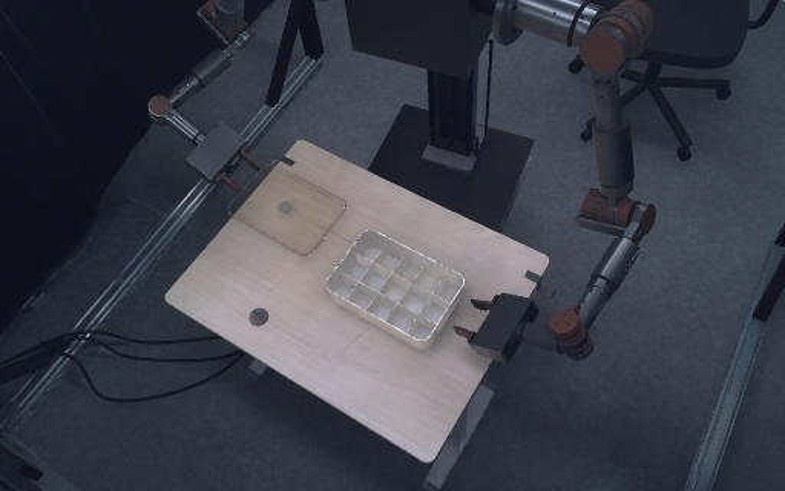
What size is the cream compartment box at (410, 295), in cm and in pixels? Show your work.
True size ≈ 30.6 cm
Endpoints: (343, 257), (449, 317)
Apparent size = sqrt((449 - 343)^2 + (317 - 257)^2) = 122 px
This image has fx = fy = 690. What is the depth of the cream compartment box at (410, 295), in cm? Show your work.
Distance from the camera = focal length * true size / apparent size = 690 * 30.6 / 122 = 173.1 cm
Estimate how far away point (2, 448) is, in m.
2.025
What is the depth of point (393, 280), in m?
1.727
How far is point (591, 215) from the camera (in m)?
1.481
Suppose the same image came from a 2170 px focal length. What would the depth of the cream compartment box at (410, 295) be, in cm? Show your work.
Distance from the camera = focal length * true size / apparent size = 2170 * 30.6 / 122 = 544.3 cm
